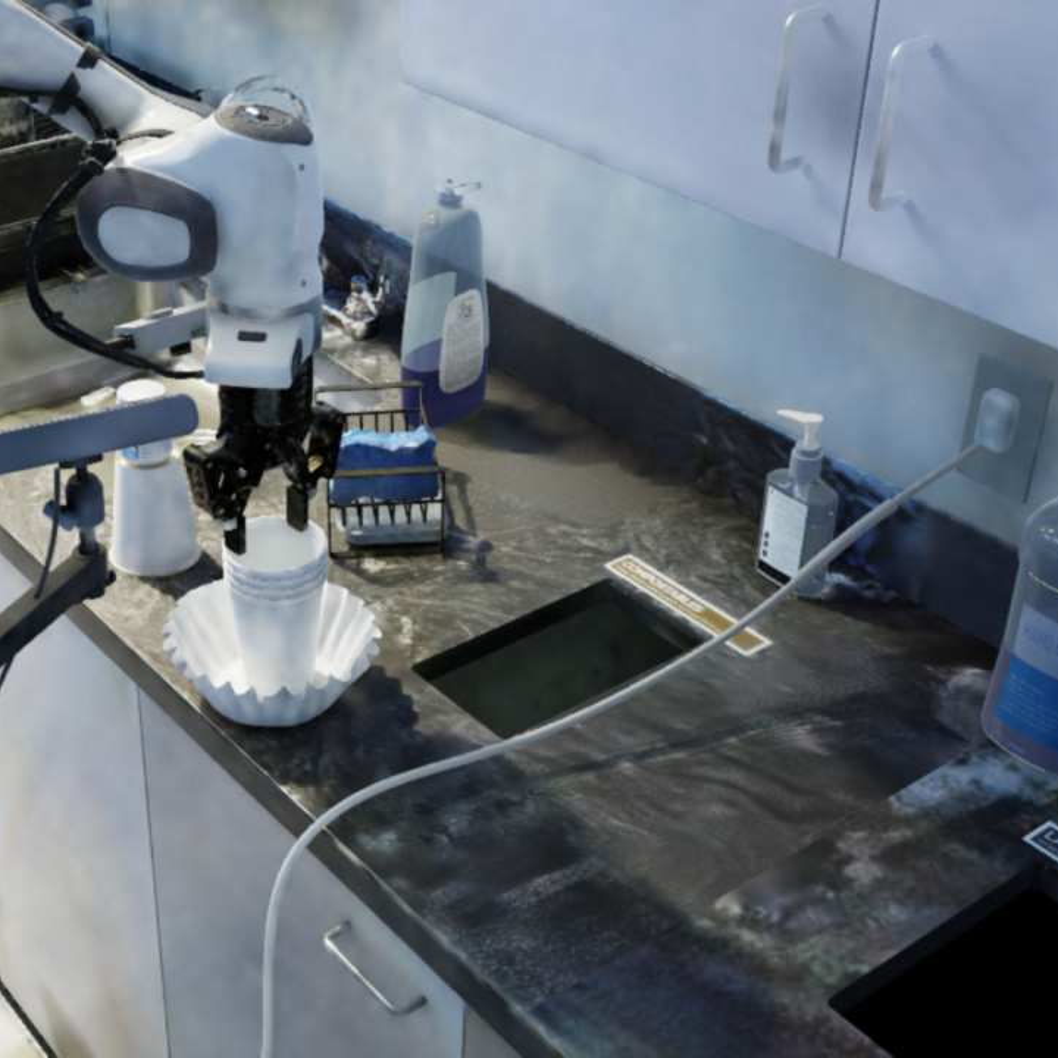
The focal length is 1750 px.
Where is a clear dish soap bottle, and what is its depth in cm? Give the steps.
Position in the image: (429, 357)
Endpoints: (444, 204), (444, 425)
Span in the image = 425 − 204 = 221 px
Actual span ≈ 24.1 cm
Distance = focal length × actual span ÷ span in the image = 1750 × 24.1 ÷ 221 = 190.8 cm
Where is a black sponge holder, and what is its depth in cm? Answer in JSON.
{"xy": [351, 473], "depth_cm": 161.6}
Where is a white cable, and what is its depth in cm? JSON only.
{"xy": [994, 415], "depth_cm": 144.9}
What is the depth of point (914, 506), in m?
1.55
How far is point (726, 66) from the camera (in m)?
1.14
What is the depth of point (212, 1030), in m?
1.71
